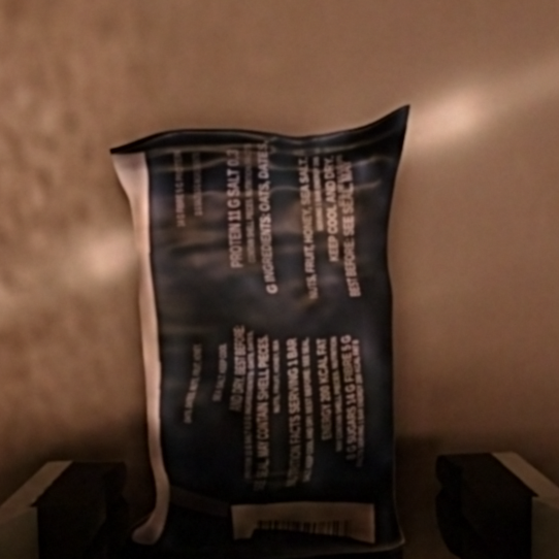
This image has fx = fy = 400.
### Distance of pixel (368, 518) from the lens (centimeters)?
approximately 9.0 centimeters

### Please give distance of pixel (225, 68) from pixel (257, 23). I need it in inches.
approximately 0.5 inches

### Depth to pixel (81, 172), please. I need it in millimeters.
approximately 96 millimeters

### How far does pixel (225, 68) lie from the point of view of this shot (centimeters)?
approximately 9.4 centimeters

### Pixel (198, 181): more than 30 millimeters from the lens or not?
yes

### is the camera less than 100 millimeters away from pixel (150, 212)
yes

